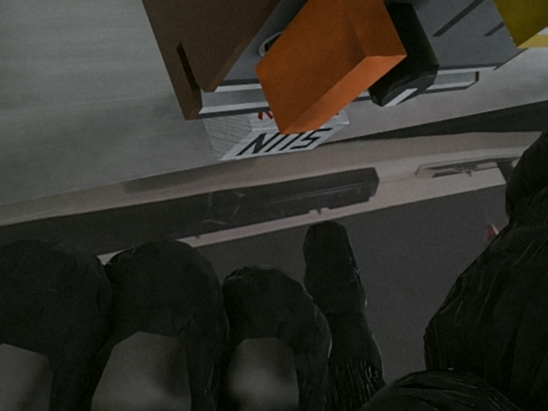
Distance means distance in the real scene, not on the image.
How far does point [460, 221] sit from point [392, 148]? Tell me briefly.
Close to 15.2 cm.
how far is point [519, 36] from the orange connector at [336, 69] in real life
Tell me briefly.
About 7.7 cm apart.
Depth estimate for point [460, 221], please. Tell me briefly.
It's 72.9 cm away.
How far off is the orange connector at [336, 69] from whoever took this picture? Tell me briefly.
12.9 cm from the camera.
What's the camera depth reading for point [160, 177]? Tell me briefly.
53.3 cm.
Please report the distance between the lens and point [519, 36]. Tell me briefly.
Maybe 16.5 cm.
